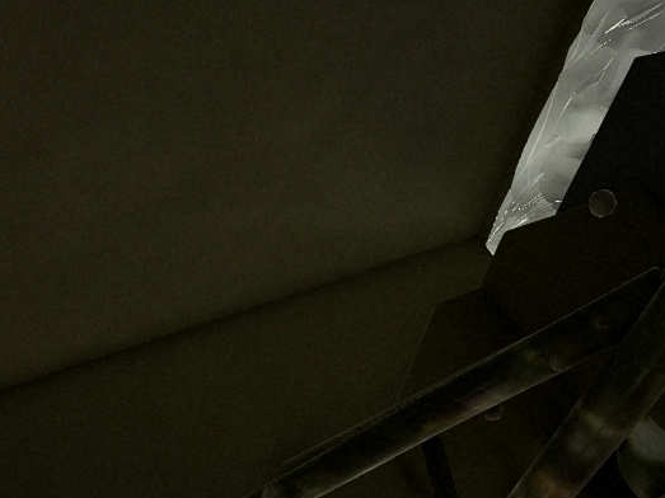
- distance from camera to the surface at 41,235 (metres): 0.29
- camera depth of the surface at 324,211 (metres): 0.36
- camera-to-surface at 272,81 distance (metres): 0.29
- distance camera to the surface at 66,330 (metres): 0.33
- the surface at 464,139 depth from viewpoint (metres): 0.38
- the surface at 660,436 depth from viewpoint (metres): 0.24
